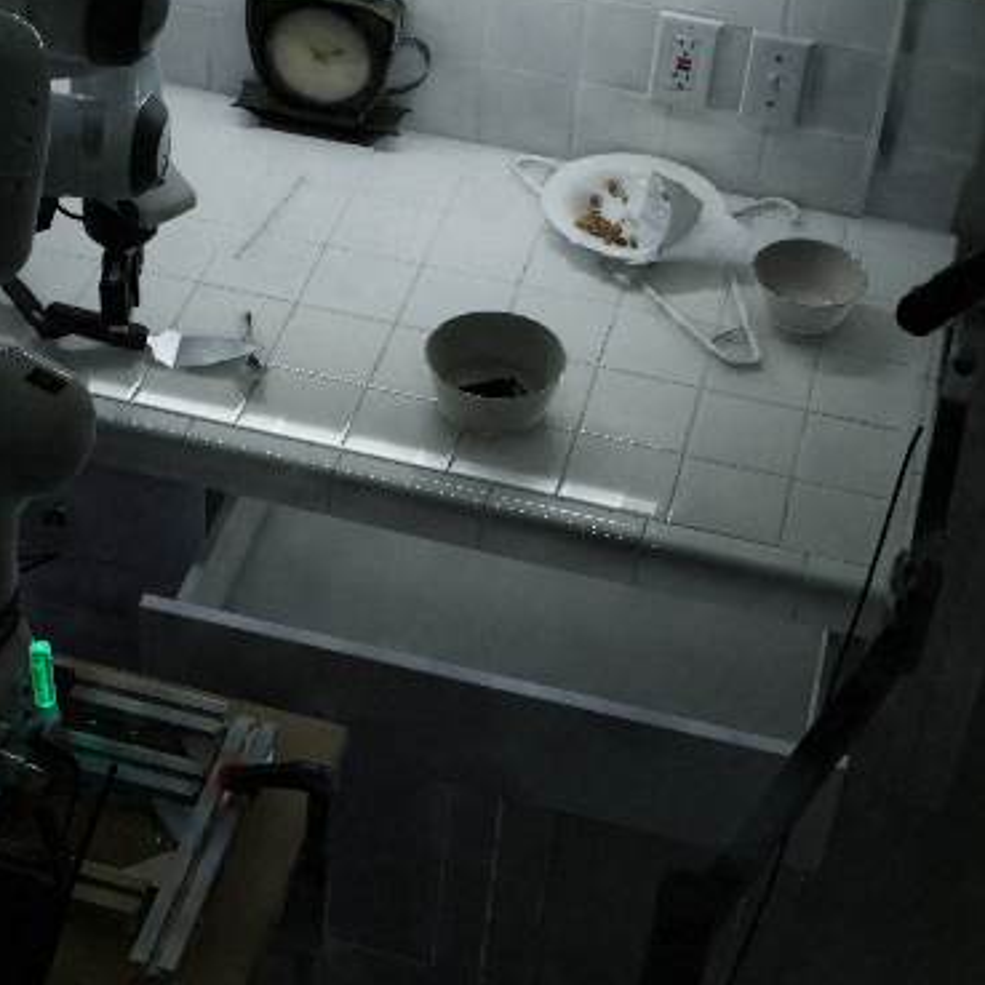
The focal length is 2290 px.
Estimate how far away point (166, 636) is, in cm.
219.0
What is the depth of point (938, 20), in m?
2.473
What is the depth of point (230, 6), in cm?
269.0
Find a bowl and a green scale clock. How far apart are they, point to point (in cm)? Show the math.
Bowl: at (455, 348), depth ≈ 236.0 cm
Green scale clock: at (351, 54), depth ≈ 263.4 cm
Gap across the image ≈ 36.2 cm
Depth gap = 263.4 − 236.0 = 27.4 cm
Distance = √(gap across the image² + depth gap²) = √(36.2² + 27.4²) = 45.4 cm
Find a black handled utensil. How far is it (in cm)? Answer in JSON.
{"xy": [161, 348], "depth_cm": 237.5}
